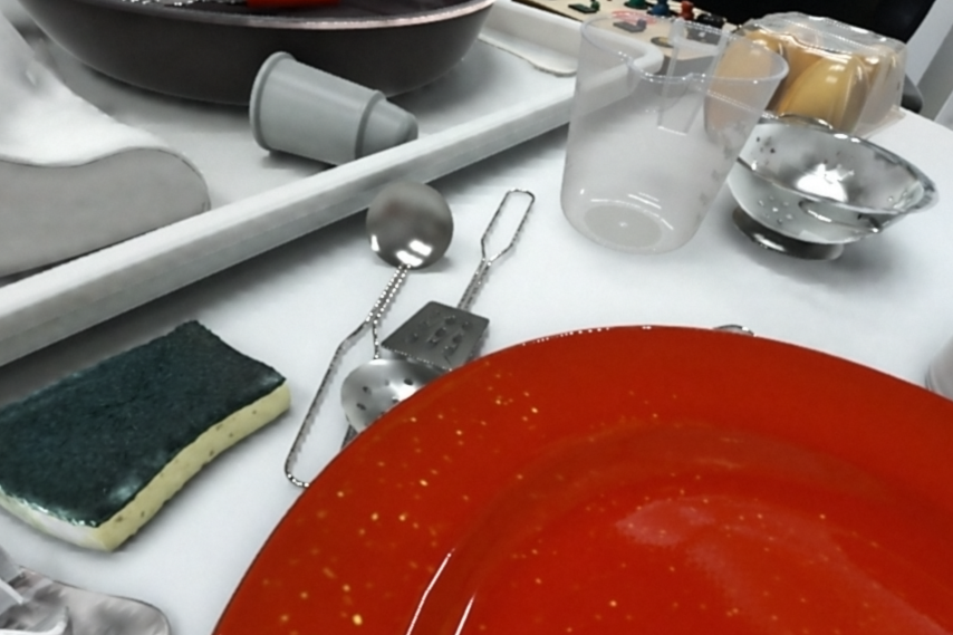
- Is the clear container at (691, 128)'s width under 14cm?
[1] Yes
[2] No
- 1
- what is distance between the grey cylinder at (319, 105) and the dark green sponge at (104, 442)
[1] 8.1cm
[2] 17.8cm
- 2
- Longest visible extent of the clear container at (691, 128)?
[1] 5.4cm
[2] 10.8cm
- 2
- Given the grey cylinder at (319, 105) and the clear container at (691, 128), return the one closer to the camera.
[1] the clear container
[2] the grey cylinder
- 1
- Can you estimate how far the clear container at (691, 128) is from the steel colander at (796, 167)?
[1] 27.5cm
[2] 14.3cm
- 2
